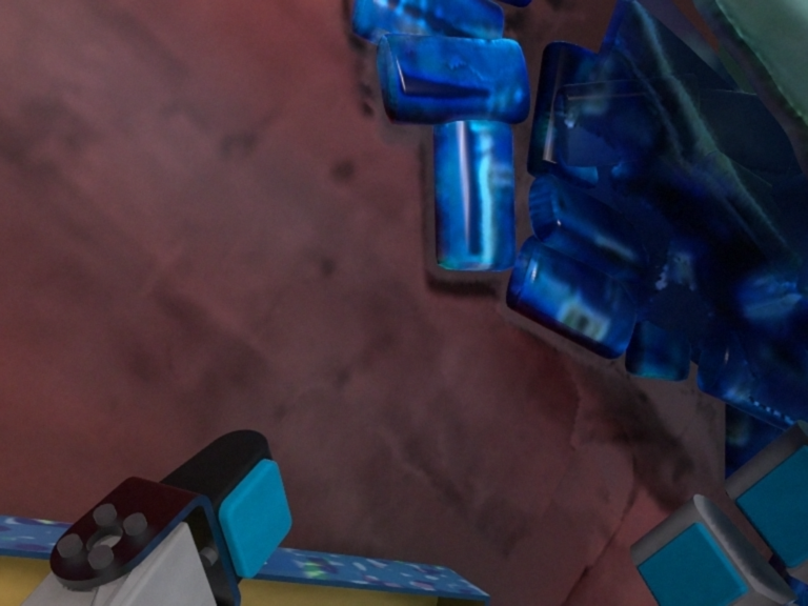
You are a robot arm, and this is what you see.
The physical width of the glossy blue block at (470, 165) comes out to 3.5 cm.
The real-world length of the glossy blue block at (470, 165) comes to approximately 6.1 cm.
